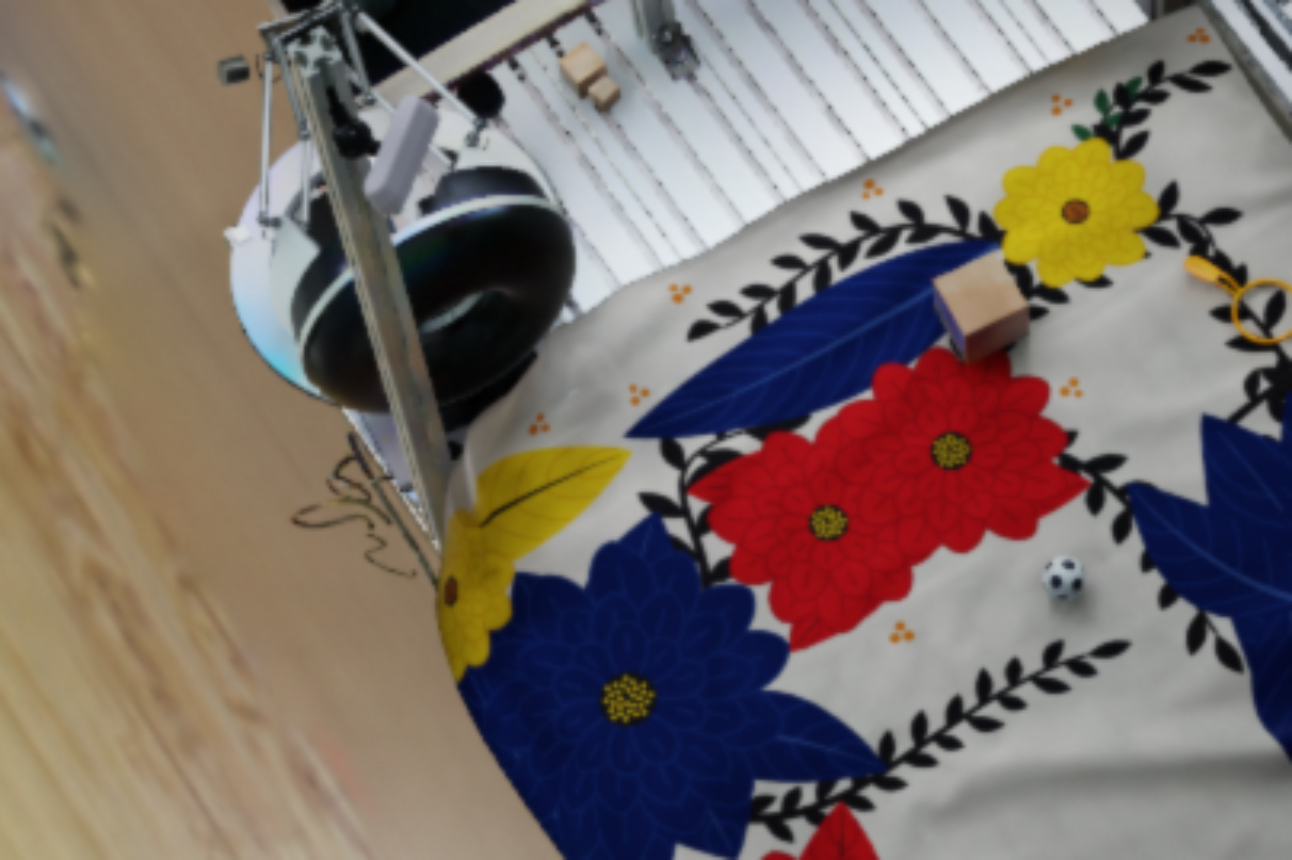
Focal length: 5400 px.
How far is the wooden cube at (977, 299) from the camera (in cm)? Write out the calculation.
Real size ≈ 8.0 cm
Opposite edges: (960, 265), (1001, 348)
Apparent size = √((1001 − 960)² + (348 − 265)²) = 93 px
Depth = focal length × real size ÷ apparent size = 5400 × 8.0 ÷ 93 = 464.5 cm
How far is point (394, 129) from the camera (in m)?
3.826
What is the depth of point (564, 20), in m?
4.724
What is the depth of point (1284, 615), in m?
4.416
